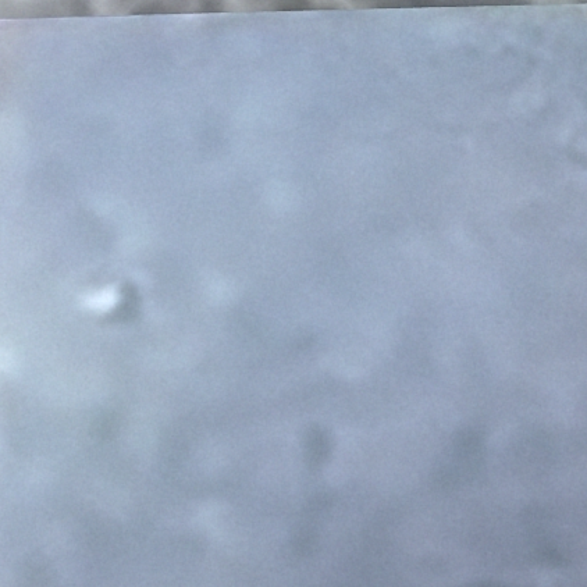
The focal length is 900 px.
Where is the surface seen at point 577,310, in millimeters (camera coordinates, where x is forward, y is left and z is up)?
(96, -31, -2)

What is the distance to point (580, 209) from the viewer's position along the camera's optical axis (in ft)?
0.32

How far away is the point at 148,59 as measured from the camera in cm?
10.6

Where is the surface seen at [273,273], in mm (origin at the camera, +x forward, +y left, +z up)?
(100, 2, 2)

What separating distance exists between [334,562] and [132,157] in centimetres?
4.9

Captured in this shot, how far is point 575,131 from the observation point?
100mm

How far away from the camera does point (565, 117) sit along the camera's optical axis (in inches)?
3.97

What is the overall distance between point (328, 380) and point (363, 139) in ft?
0.09

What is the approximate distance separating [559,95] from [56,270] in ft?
0.20

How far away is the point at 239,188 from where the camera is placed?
10.2cm

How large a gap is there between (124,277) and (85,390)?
0.041 ft

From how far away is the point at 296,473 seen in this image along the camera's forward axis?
95 mm

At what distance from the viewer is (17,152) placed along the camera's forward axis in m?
0.10

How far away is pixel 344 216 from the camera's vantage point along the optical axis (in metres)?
0.10

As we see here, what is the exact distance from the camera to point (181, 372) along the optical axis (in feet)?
0.32

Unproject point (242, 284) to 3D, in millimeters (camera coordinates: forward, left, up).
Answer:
(100, 5, 1)
